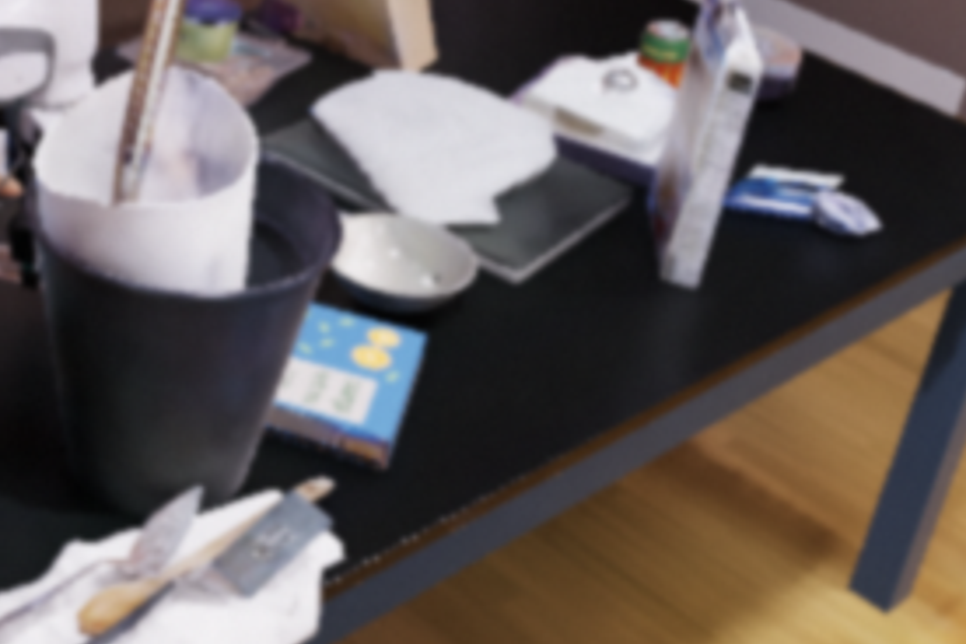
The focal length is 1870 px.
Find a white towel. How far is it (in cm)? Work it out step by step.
Pixel: (453, 162)
Edge pixels: (312, 108), (531, 181)
Apparent span = sqrt((531 - 312)^2 + (181 - 108)^2) = 231 px
True span: about 29.6 cm
Depth = focal length * true span / apparent span = 1870 * 29.6 / 231 = 239.6 cm
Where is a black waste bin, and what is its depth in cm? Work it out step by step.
Pixel: (166, 397)
Edge pixels: (53, 354), (304, 323)
Apparent span = sqrt((304 - 53)^2 + (354 - 323)^2) = 253 px
True span: about 22.1 cm
Depth = focal length * true span / apparent span = 1870 * 22.1 / 253 = 163.3 cm
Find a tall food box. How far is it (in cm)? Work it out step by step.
Pixel: (684, 169)
Edge pixels: (664, 279), (741, 4)
Apparent span = sqrt((741 - 664)^2 + (279 - 4)^2) = 286 px
True span: about 32.7 cm
Depth = focal length * true span / apparent span = 1870 * 32.7 / 286 = 213.8 cm
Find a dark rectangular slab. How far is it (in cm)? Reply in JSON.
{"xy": [561, 187], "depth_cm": 227.4}
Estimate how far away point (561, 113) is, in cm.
238.7
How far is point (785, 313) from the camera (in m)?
2.120
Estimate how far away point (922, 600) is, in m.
2.886
